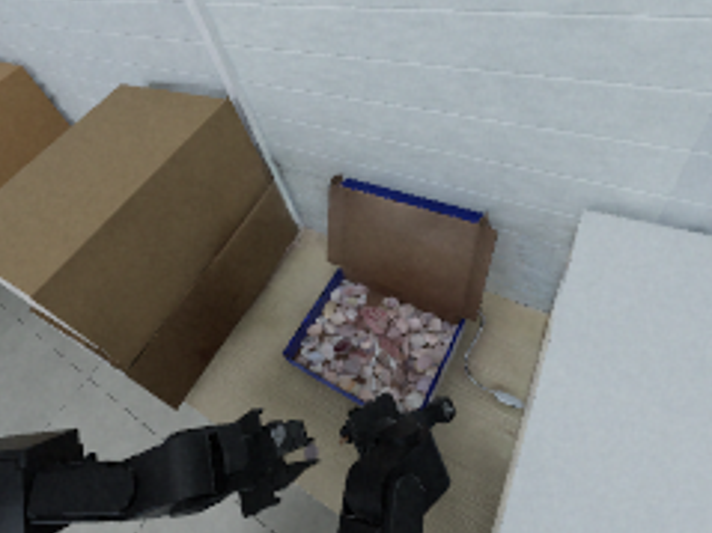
How wide is the carton located at [138, 150] from the gripper's point of view (centimeters)? Just the number. 44.3
distance camera the carton located at [138, 150]
(in centimeters) Just the number. 77.4
